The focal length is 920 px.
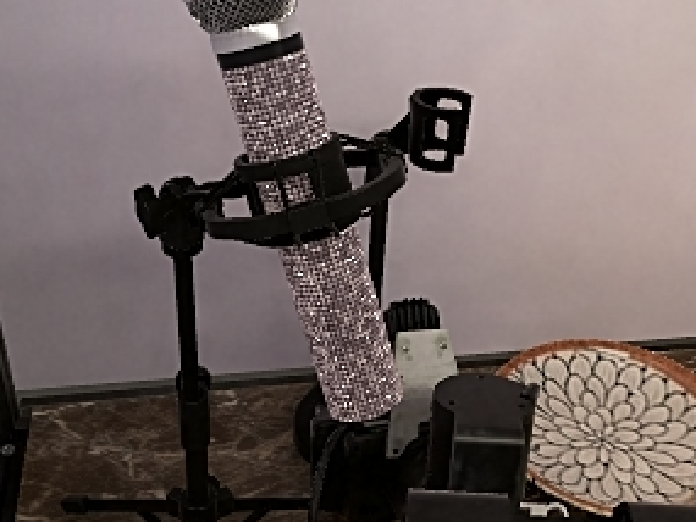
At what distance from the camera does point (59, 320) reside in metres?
0.783

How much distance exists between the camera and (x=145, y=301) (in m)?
0.786

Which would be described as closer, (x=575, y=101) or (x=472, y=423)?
(x=472, y=423)

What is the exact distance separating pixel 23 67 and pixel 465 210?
35.9 cm

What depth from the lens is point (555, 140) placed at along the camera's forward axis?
0.763 metres

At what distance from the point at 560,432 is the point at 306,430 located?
8.29 inches

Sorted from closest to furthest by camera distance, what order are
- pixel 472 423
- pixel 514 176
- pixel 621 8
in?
pixel 472 423
pixel 621 8
pixel 514 176

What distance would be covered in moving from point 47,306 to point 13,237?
0.223 ft

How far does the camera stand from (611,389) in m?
0.807

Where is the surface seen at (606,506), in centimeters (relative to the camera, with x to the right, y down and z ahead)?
(19.2, 18.2, 67.1)

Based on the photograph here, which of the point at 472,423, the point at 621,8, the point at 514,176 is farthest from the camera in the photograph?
the point at 514,176

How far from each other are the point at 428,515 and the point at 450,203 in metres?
0.542

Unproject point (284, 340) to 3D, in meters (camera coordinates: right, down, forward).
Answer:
(-0.056, 0.071, 0.832)

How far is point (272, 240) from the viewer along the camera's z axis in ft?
1.374

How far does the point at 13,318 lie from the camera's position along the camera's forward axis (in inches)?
30.49

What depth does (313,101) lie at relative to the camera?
1.343ft

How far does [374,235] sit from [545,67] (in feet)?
0.681

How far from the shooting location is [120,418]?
30.14 inches

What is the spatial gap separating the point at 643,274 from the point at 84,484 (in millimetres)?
523

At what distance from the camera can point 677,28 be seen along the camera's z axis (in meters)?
0.724

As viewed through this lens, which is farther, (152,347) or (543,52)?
(152,347)

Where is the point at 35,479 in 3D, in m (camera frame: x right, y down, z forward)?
(-0.229, 0.161, 0.708)

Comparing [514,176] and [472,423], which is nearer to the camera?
[472,423]
